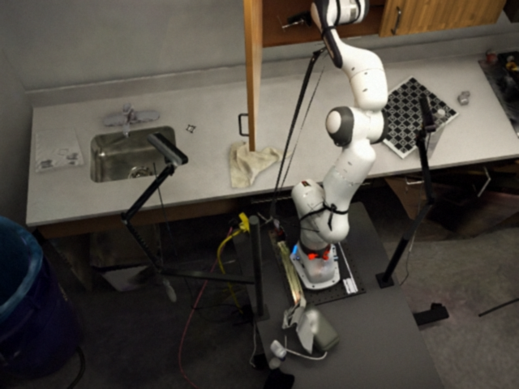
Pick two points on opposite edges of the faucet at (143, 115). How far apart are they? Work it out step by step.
True size ≈ 10.9 cm
Opposite edges: (135, 117), (159, 114)
Size in the image = √((159 - 135)² + (117 - 114)²) = 24 px
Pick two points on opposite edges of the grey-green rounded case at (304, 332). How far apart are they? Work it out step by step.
True size ≈ 21.2 cm
Opposite edges: (283, 311), (326, 354)
Size in the image = √((326 - 283)² + (354 - 311)²) = 61 px
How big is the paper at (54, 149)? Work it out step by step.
True size ≈ 19.1 cm
Opposite edges: (35, 152), (79, 146)
Size in the image = √((79 - 35)² + (152 - 146)²) = 44 px
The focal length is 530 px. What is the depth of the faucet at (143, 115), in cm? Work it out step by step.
Depth = focal length × true size / size in the image = 530 × 10.9 / 24 = 240.7 cm
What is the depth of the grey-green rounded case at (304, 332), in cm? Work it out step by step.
Depth = focal length × true size / size in the image = 530 × 21.2 / 61 = 184.2 cm
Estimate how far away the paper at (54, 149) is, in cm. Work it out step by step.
Depth = focal length × true size / size in the image = 530 × 19.1 / 44 = 230.1 cm
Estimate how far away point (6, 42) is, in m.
2.175
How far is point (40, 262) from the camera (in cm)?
213.2
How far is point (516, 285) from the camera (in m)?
2.927
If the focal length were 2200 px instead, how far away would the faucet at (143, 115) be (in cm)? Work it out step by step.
Depth = focal length × true size / size in the image = 2200 × 10.9 / 24 = 999.2 cm
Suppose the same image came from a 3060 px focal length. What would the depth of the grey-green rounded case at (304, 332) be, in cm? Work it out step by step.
Depth = focal length × true size / size in the image = 3060 × 21.2 / 61 = 1063.5 cm
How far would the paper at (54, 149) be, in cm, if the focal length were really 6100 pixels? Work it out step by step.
Depth = focal length × true size / size in the image = 6100 × 19.1 / 44 = 2648.0 cm
